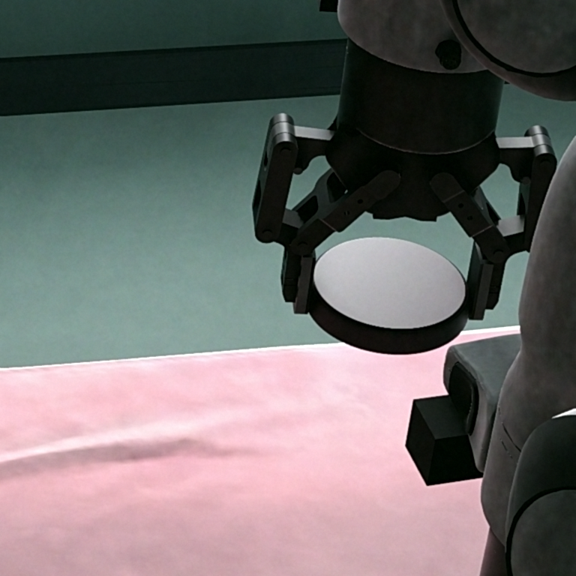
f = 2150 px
Tell me if the surface at (55, 71) is farther away than the surface at (364, 420).
Yes

I'd like to know which is nearer the camera: the surface at (568, 407) or the surface at (330, 70).
Looks like the surface at (568, 407).

Which one is less deep in the scene, the surface at (157, 64) or the surface at (535, 58)?
The surface at (535, 58) is closer.

